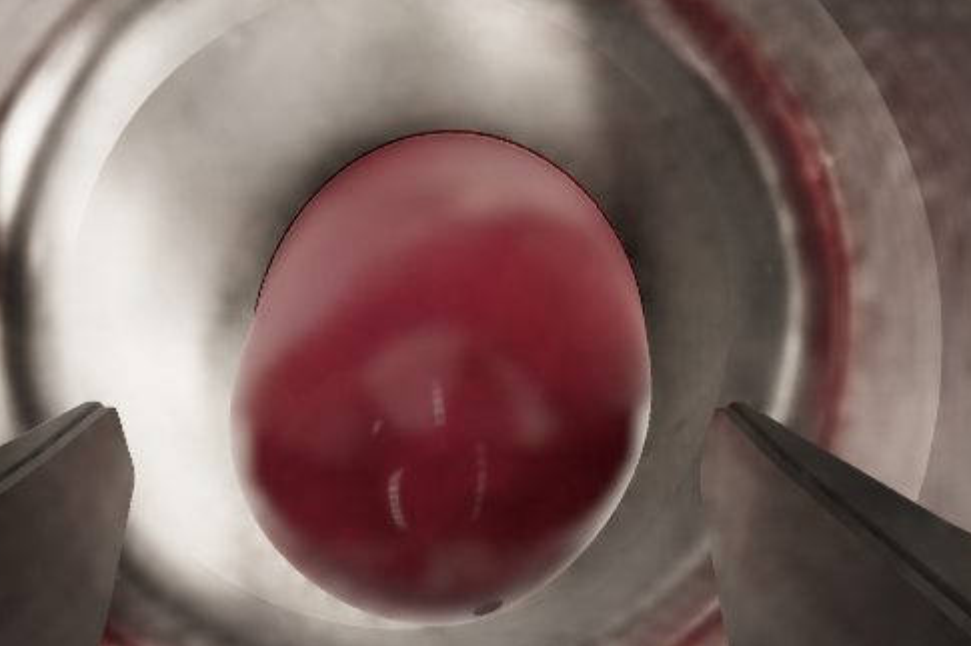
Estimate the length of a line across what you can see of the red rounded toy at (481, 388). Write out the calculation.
Actual span ≈ 3.4 cm
Endpoints: (252, 322), (644, 436)
Span in pixels = √((644 - 252)² + (436 - 322)²) = 408 px
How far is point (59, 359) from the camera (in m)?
0.135
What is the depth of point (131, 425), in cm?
13.5
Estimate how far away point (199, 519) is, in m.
0.137
